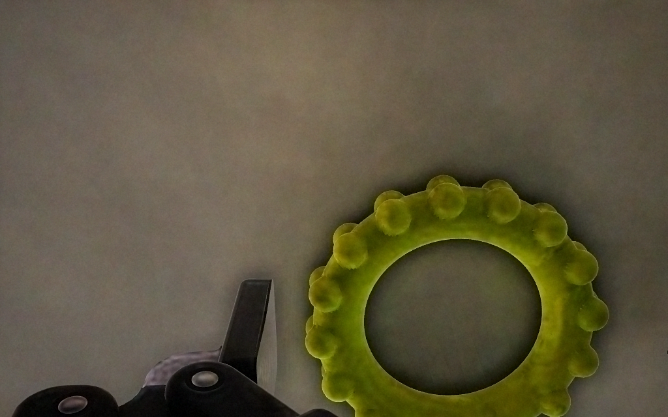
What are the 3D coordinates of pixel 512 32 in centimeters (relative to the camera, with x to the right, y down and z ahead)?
(3.7, -3.7, 15.4)

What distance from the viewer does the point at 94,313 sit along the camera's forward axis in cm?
17.3

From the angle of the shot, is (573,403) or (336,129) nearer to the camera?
(336,129)

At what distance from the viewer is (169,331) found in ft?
0.573

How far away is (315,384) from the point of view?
7.08 inches

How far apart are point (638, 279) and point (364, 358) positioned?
67mm

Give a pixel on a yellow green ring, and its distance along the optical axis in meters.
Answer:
(572, 276), 0.158 meters

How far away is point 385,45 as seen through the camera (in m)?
0.155

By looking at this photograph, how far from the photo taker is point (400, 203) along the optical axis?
0.155 metres

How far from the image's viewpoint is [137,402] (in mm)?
117

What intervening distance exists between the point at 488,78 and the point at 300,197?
48 mm

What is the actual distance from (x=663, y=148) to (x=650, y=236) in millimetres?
21

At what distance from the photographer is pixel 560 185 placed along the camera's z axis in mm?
165

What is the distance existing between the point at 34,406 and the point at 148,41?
80 mm

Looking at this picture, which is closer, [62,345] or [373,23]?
[373,23]

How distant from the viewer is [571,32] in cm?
15.5

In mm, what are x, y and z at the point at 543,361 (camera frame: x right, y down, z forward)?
(48, 35, 167)

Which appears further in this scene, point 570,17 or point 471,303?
point 471,303
